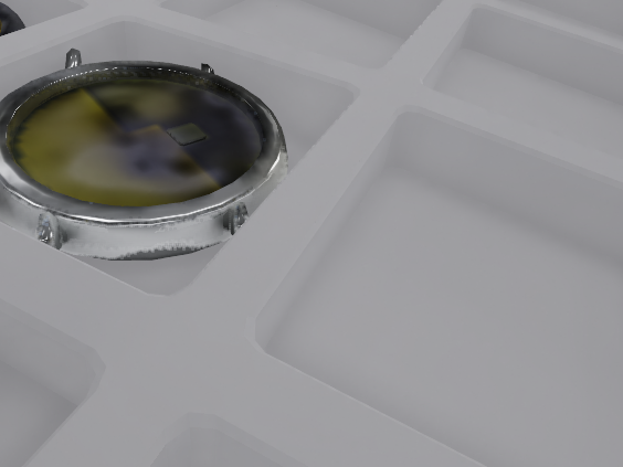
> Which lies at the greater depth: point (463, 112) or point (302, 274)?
Point (463, 112)
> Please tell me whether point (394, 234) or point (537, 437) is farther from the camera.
Point (394, 234)
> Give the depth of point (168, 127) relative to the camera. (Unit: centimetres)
10.1 centimeters
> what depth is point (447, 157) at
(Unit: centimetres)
10.2 centimeters
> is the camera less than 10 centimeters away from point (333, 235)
Yes
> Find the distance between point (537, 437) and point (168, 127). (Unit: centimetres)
8.6 centimeters
